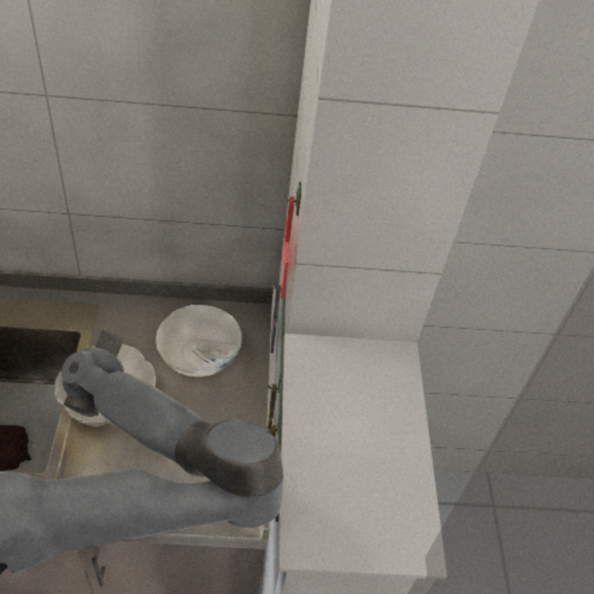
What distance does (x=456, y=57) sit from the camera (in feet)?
2.832

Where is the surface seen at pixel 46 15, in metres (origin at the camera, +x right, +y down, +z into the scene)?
(-0.427, -0.481, 1.235)

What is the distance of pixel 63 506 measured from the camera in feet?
2.897

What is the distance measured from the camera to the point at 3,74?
4.336 ft

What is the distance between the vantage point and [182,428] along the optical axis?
40.29 inches

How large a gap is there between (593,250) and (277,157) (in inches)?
29.57

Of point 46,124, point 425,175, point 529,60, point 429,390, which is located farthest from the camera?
point 429,390

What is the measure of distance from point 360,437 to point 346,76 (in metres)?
0.553

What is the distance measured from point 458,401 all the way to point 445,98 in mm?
1369

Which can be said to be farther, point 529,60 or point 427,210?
point 529,60

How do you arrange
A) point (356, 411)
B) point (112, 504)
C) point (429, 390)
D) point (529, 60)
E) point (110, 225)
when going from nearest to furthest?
1. point (112, 504)
2. point (356, 411)
3. point (529, 60)
4. point (110, 225)
5. point (429, 390)

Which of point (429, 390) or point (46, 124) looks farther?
point (429, 390)

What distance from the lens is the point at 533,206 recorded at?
5.105 ft

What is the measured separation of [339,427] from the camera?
115.2cm

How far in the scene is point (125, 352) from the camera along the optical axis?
162.3cm

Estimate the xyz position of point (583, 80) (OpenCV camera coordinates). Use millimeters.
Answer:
(518, -392, 1324)

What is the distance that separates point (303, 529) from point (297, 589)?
13.2cm

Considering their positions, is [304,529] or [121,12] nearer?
[304,529]

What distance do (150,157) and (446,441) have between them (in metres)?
1.347

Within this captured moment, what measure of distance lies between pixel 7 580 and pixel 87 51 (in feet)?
3.876

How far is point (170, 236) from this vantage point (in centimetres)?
163.2

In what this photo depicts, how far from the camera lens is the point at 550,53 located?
50.58 inches

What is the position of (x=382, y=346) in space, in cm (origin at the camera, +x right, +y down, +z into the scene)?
(14.8, 8.5, 126.5)
